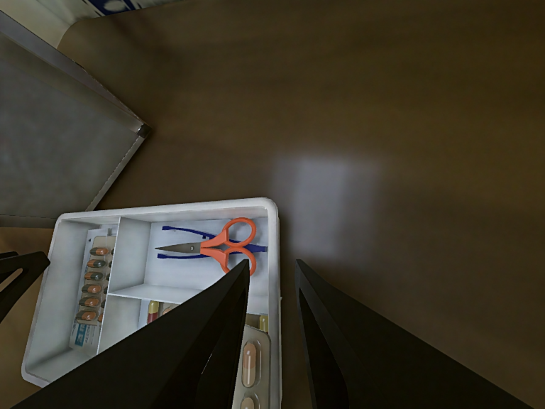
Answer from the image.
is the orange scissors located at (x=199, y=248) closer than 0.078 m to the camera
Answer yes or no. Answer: no
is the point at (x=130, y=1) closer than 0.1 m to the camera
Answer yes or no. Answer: no
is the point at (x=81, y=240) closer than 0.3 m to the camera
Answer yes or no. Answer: yes
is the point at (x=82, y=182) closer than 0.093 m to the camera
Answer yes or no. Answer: no
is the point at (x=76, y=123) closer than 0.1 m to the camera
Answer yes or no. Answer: no
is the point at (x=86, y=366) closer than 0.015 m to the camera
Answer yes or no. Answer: no
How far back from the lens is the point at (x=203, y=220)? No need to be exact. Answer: 0.16 m
